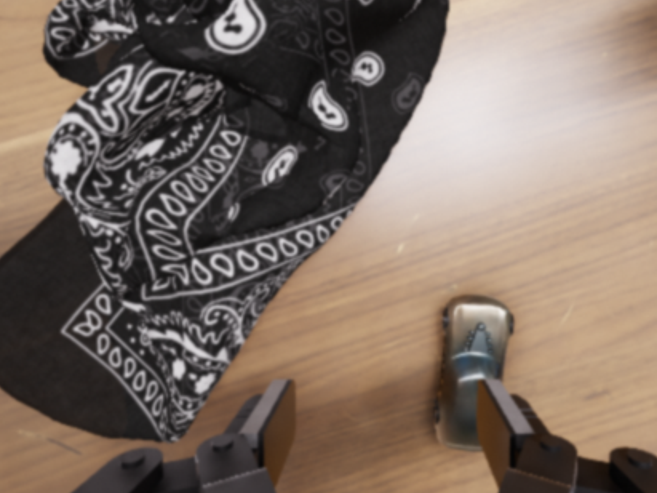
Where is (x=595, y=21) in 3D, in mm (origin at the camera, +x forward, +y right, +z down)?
(195, 142, -118)

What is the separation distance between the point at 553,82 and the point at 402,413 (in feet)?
0.645

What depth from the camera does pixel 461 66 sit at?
0.209 metres

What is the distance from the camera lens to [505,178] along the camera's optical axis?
0.211 meters

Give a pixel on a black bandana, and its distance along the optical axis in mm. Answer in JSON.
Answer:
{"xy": [176, 255], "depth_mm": 186}

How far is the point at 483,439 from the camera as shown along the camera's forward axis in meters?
0.135

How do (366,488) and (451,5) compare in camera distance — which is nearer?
(451,5)

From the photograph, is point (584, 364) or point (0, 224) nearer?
point (584, 364)

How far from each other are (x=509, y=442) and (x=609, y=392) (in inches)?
6.03

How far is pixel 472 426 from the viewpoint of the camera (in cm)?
20.7

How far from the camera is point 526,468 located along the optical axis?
0.091 metres

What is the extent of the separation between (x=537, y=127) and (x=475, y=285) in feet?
0.298

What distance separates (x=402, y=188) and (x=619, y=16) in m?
0.144

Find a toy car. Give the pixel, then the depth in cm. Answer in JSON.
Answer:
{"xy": [480, 316], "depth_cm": 20.7}

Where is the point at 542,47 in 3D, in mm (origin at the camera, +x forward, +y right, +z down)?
(201, 116, -105)

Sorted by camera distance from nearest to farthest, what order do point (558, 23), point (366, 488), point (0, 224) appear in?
1. point (558, 23)
2. point (366, 488)
3. point (0, 224)

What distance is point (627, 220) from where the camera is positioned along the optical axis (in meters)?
0.202

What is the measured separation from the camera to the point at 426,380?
0.229m

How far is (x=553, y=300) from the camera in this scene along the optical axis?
21.3 cm
